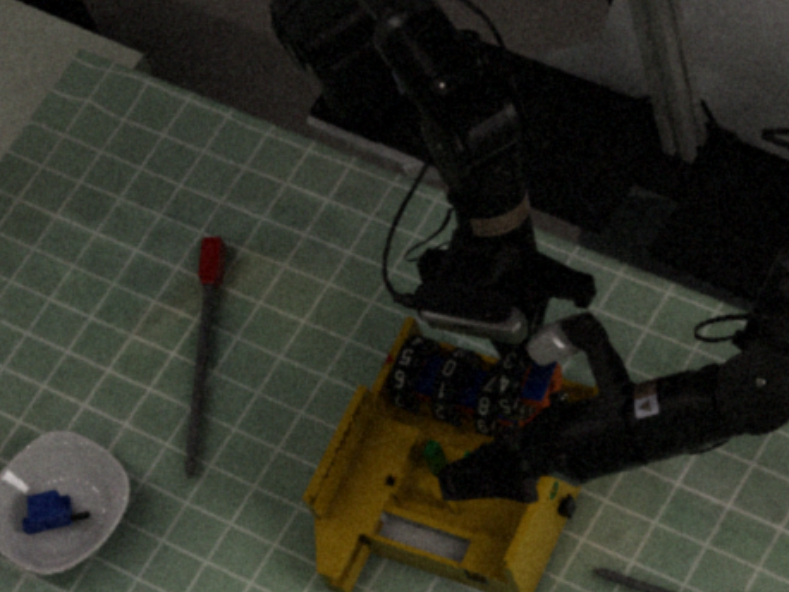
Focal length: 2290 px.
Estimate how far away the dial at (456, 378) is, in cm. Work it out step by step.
True span ~ 6.6 cm
Opposite edges: (440, 422), (468, 349)
Span in pixels = sqrt((468 - 440)**2 + (422 - 349)**2) = 78 px
Distance from the camera = focal length * true span / span in pixels = 2290 * 6.6 / 78 = 193.8 cm
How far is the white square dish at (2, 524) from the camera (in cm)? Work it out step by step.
True span ~ 12.7 cm
Opposite edges: (3, 555), (108, 450)
Span in pixels = sqrt((108 - 3)**2 + (555 - 450)**2) = 148 px
Distance from the camera = focal length * true span / span in pixels = 2290 * 12.7 / 148 = 196.5 cm
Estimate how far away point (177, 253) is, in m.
2.124
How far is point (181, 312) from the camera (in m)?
2.093
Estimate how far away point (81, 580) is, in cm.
198.7
